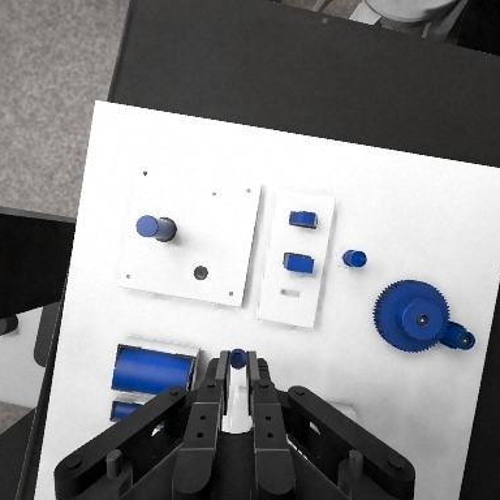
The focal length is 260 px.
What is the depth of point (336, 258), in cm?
23.1
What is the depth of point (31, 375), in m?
0.79
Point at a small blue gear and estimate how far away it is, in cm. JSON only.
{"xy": [455, 331], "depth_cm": 21.8}
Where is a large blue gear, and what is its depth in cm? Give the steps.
Position in the image: (391, 320)
Edge pixels: (398, 348), (424, 282)
Apparent size = √((424 - 398)² + (348 - 282)²) = 71 px
Physical size ≈ 6.2 cm
Depth = focal length · physical size / apparent size = 260 · 6.2 / 71 = 22.7 cm
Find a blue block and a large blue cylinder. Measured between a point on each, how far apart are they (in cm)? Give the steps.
Blue block: pixel (307, 219), depth ≈ 20.6 cm
Large blue cylinder: pixel (158, 378), depth ≈ 20.2 cm
Gap across the image ≈ 17.1 cm
Depth gap = 20.6 - 20.2 = 0.4 cm
Total distance = √(gap across the image² + depth gap²) = √(17.1² + 0.4²) = 17.1 cm
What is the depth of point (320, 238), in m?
0.22
